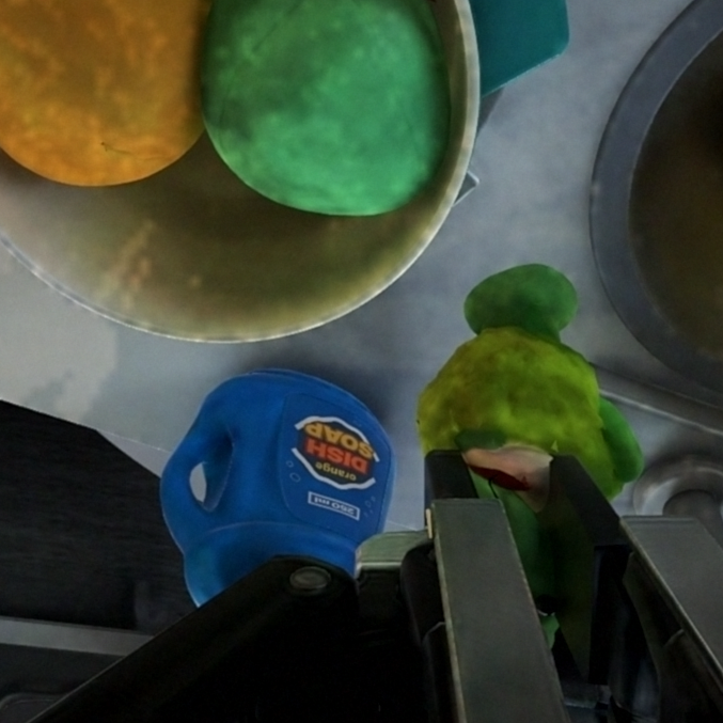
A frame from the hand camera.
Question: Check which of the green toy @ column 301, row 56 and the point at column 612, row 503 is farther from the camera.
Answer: the point at column 612, row 503

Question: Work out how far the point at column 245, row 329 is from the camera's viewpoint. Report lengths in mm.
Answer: 241mm

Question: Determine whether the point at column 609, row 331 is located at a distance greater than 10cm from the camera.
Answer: yes

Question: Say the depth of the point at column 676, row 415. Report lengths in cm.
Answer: 33.1cm

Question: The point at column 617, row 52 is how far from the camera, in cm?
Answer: 28.1cm

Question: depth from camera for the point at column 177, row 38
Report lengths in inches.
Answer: 8.2in

